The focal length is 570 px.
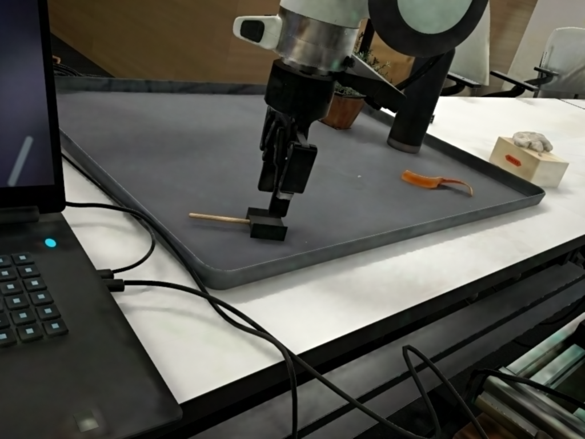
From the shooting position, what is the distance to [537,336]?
2.054 m

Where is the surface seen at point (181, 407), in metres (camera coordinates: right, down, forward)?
(-0.086, 0.146, 0.443)

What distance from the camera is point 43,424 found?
1.223 feet

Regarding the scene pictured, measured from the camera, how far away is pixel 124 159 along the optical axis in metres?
0.806

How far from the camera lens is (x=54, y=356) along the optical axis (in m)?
0.423

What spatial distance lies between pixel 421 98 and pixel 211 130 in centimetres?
42.6

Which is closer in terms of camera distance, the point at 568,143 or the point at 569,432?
the point at 569,432

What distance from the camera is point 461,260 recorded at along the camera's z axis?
0.796 meters

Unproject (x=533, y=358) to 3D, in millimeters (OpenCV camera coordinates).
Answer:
(269, 155, 638)

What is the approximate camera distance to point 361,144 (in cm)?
115.5

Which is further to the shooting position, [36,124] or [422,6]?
[36,124]

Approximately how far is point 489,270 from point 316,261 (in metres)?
0.270

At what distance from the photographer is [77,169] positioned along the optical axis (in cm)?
74.0

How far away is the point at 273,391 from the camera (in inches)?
57.92

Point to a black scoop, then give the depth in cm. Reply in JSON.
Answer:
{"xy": [269, 231], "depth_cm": 69.8}

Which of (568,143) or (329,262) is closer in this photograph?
(329,262)

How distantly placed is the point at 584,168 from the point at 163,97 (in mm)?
1103

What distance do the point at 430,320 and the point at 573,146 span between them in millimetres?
724

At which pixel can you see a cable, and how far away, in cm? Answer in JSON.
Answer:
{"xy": [323, 380], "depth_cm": 50.1}
